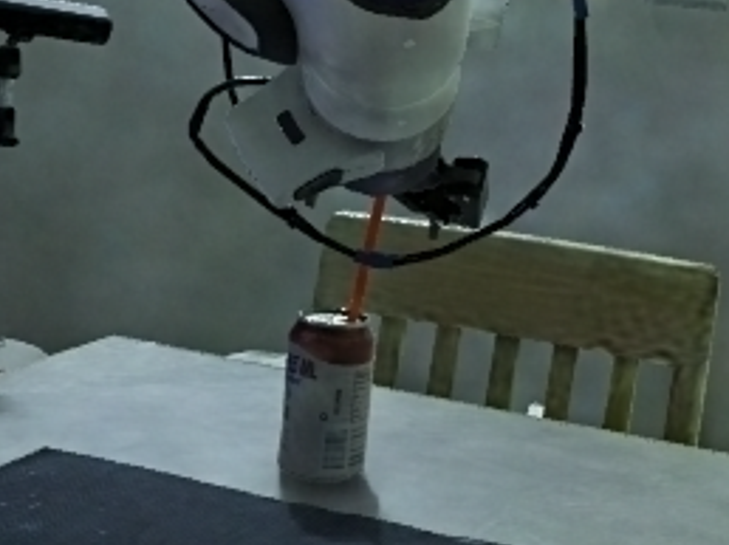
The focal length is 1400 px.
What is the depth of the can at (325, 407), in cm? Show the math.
Real span ≈ 13.2 cm
Endpoints: (319, 482), (335, 307)
Span in pixels = √((335 − 319)² + (482 − 307)²) = 176 px
Distance from the camera = focal length × real span ÷ span in pixels = 1400 × 13.2 ÷ 176 = 105.0 cm
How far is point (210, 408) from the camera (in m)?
1.21
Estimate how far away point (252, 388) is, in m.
1.28
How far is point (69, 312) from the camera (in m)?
2.44
